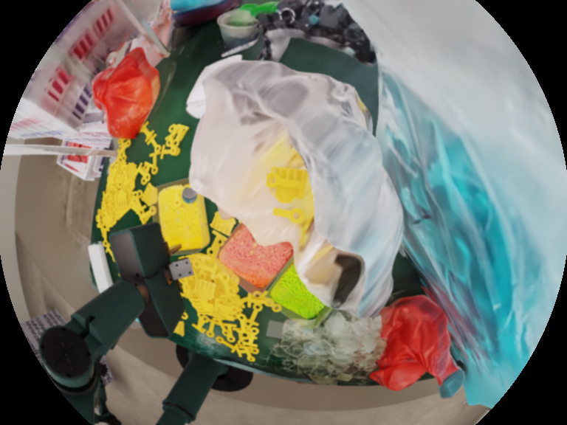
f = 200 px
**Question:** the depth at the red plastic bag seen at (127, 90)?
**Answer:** Approx. 29.3 cm.

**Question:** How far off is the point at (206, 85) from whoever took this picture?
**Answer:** Approx. 22.7 cm.

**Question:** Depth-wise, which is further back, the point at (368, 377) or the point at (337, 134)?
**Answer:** The point at (368, 377).

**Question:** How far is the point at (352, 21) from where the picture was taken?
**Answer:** Approx. 22.7 cm.

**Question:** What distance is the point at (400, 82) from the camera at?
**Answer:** Approx. 17.8 cm.

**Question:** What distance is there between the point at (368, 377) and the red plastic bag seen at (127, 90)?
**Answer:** Approx. 94.2 cm.

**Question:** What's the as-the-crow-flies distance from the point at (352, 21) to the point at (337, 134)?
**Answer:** Approx. 28.2 cm.

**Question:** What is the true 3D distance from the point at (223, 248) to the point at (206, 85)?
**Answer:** Approx. 28.3 cm.

